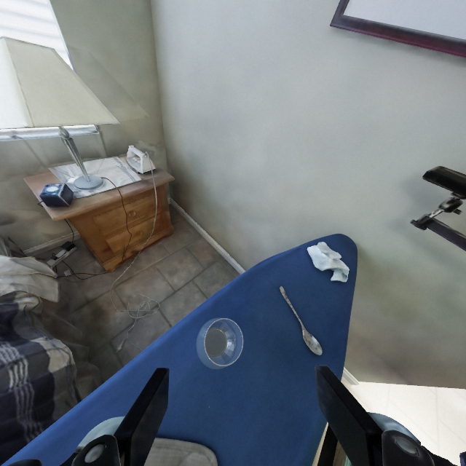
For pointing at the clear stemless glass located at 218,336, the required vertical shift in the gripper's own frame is down.
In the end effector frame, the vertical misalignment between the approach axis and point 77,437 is 210 mm down.
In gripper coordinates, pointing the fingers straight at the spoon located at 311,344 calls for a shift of 191 mm to the right and 150 mm down.
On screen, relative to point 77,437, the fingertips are higher.
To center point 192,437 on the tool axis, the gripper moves 75 mm to the left and 238 mm down.
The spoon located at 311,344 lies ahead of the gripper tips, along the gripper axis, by 320 mm.
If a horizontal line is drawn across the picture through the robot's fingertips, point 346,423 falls below it.
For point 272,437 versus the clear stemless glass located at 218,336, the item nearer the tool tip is the clear stemless glass located at 218,336.
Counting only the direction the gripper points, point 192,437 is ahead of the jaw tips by 203 mm.
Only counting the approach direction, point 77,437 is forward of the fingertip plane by 174 mm.
